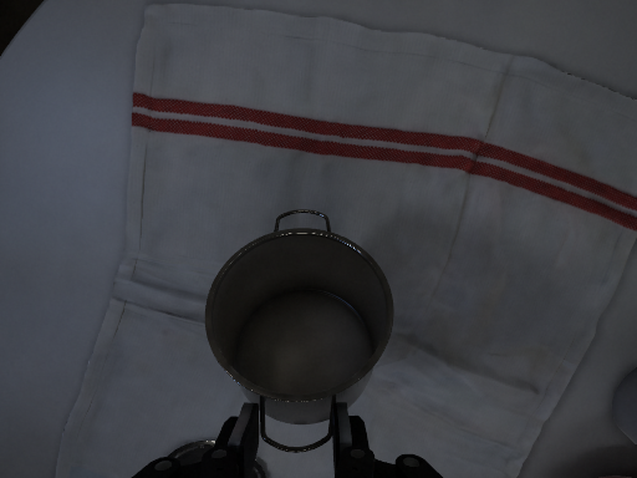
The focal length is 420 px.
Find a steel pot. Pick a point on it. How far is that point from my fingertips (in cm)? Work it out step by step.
Where the fingertips would meet: at (295, 419), depth ~ 19.9 cm
Steel pot: at (295, 283), depth ~ 28.8 cm
Ahead = object depth - fingertip depth = 28.8 - 19.9 = 8.9 cm
Right of the fingertips ~ -0.5 cm
Down from the fingertips ~ -5.5 cm
Total distance = sqrt(ahead**2 + right**2 + down**2) = sqrt(8.9**2 + (-0.5)**2 + (-5.5)**2) = 10.5 cm
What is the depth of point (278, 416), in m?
0.23
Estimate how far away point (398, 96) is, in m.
0.30
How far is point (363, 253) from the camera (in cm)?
23.2
